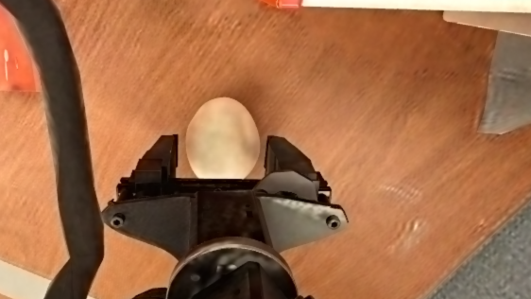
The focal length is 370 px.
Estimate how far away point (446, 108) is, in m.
0.23
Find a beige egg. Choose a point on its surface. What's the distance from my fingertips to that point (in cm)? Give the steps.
Where the fingertips would meet: pixel (221, 151), depth ≈ 21.6 cm
Beige egg: pixel (209, 134), depth ≈ 20.3 cm
Forward = object depth - fingertip depth = 20.3 - 21.6 = -1.3 cm
Right of the fingertips ≈ -0.7 cm
Down from the fingertips ≈ -1.0 cm
Total distance = √(forward² + right² + down²) = √((-1.3)² + (-0.7)² + (-1.0)²) = 1.8 cm
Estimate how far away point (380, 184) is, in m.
0.25
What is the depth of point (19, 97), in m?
0.23
